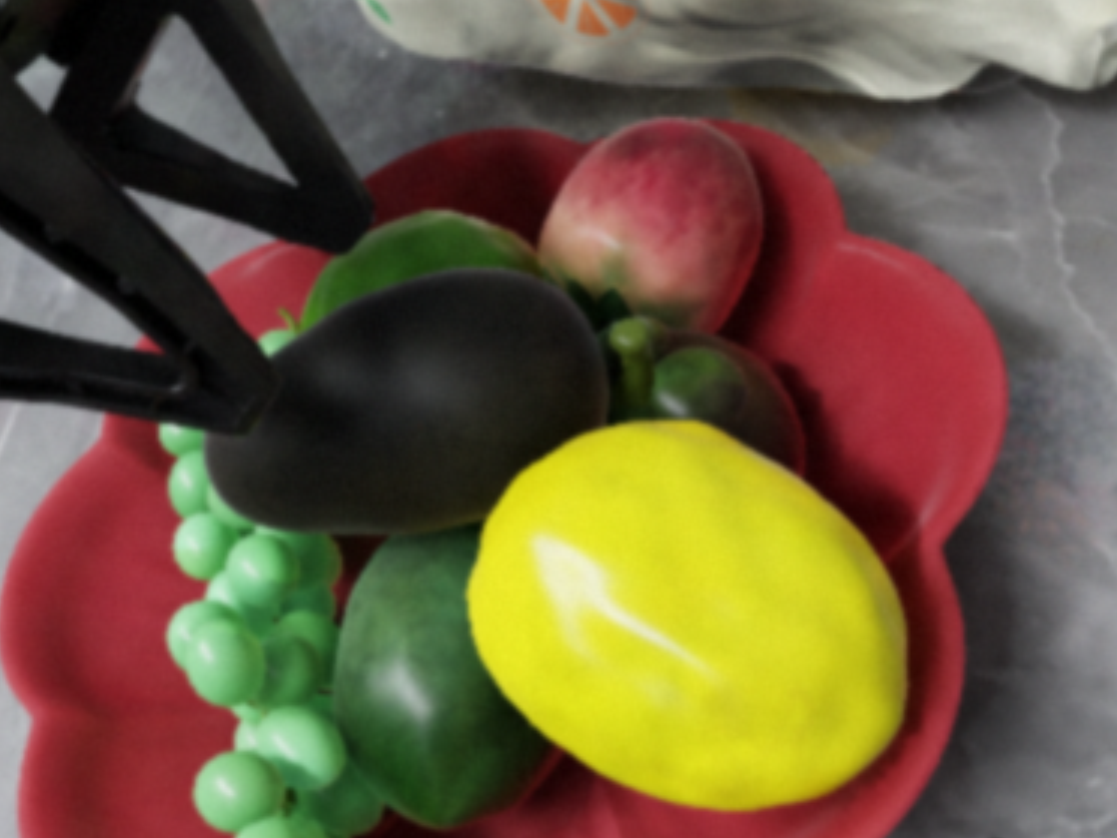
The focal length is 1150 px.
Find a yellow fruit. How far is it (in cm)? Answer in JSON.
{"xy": [668, 656], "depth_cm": 17.3}
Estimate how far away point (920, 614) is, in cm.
20.0
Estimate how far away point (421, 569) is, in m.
0.235
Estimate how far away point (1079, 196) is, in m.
0.308
